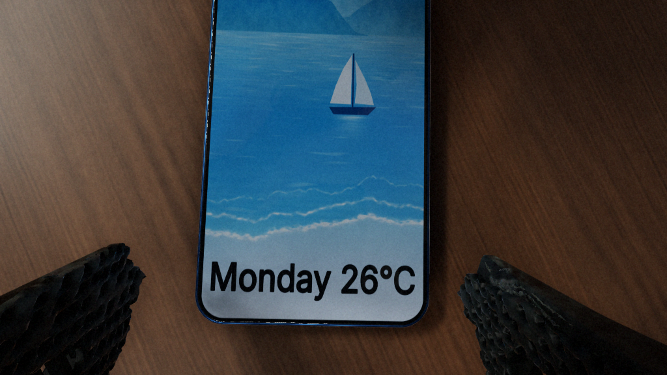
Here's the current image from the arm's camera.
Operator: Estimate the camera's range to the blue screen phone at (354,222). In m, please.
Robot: around 0.125 meters
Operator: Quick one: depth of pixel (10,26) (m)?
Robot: around 0.133 meters
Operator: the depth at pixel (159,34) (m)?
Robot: around 0.136 meters
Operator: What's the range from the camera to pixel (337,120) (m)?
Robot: around 0.128 meters
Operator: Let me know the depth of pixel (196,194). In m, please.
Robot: around 0.132 meters
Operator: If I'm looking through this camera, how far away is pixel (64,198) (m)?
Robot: around 0.129 meters
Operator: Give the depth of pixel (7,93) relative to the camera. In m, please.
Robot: around 0.131 meters
